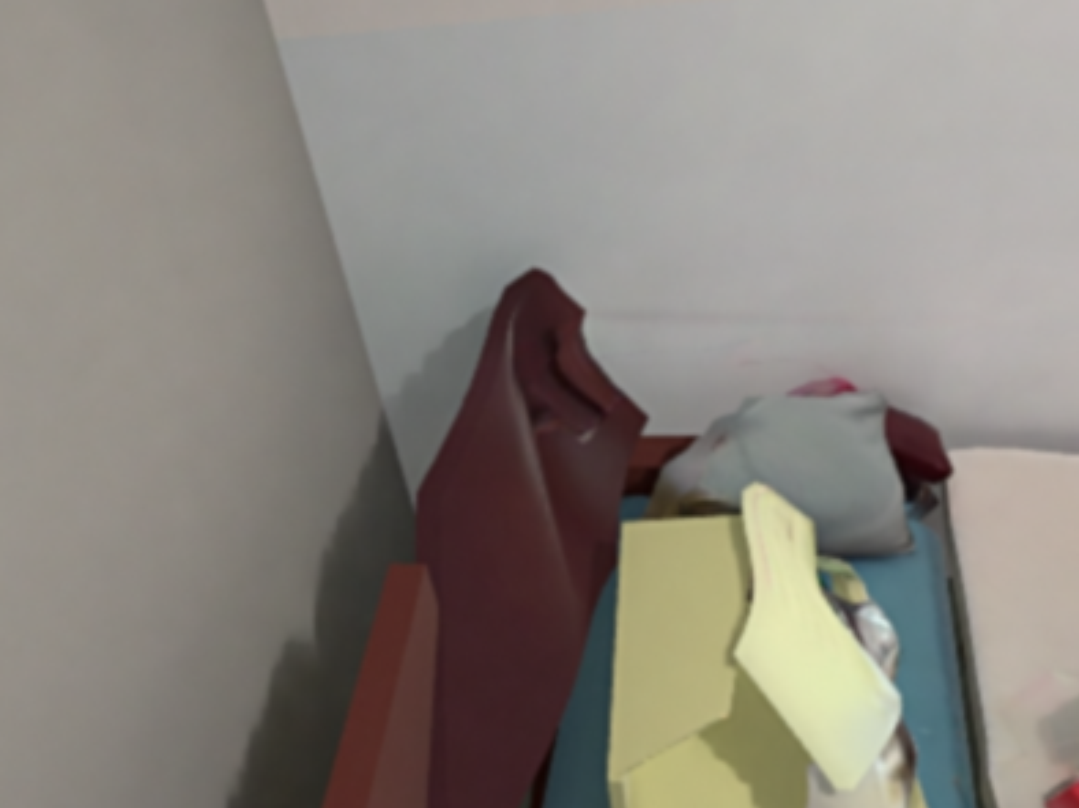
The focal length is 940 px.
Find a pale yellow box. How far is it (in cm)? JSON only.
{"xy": [702, 746], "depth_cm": 144.8}
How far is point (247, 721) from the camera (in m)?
1.51
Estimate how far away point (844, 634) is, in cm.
134.6
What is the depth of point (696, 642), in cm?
136.2
